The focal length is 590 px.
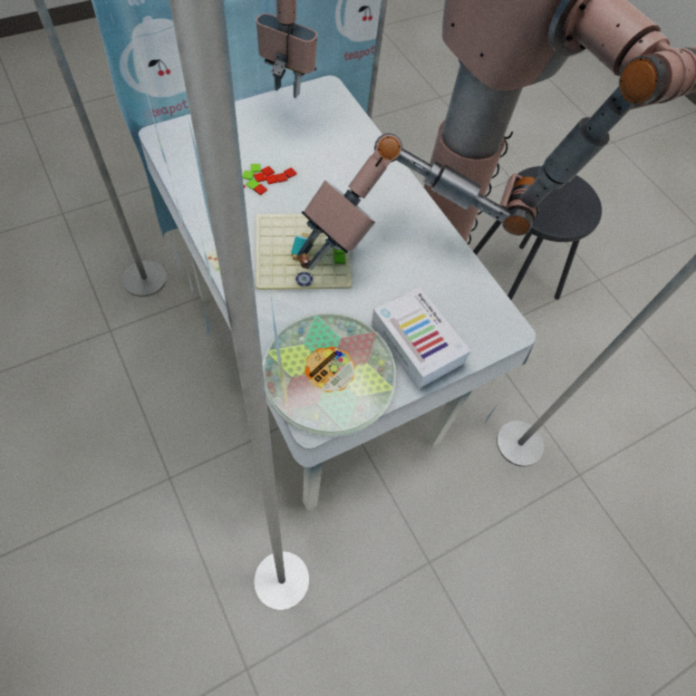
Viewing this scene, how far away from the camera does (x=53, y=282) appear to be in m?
2.166

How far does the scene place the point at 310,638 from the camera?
166.1 cm

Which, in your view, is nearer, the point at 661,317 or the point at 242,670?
the point at 242,670

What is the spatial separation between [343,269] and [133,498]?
3.339ft

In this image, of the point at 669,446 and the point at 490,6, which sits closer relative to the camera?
the point at 490,6

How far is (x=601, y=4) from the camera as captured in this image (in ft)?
3.357

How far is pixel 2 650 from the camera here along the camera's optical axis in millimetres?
1588

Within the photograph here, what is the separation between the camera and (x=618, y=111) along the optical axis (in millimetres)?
1021

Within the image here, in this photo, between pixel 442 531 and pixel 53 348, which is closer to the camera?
pixel 442 531

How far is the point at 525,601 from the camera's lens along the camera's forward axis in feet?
5.754

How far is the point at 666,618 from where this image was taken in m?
1.761

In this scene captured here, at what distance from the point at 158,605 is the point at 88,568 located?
0.235 meters

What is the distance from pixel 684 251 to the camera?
8.149 ft

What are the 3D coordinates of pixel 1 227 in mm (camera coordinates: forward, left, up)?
(2269, 1342, 469)

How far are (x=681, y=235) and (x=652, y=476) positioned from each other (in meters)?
1.146

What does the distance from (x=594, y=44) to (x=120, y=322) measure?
170.8 cm

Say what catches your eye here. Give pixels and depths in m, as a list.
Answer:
- white bead toy box (395, 323): 1.247 m

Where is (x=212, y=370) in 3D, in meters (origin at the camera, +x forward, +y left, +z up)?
(2.043, 0.472, -0.077)
